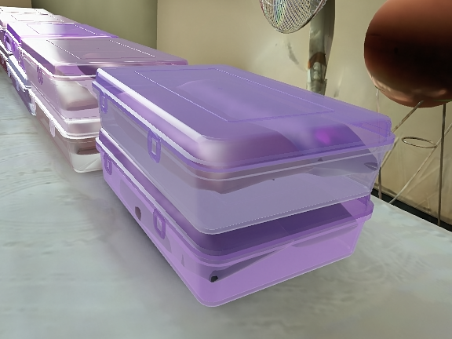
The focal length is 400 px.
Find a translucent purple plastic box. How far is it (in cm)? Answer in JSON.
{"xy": [256, 160], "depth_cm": 13.8}
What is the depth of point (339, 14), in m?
1.64
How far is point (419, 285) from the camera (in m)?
0.19
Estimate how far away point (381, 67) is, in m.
1.05
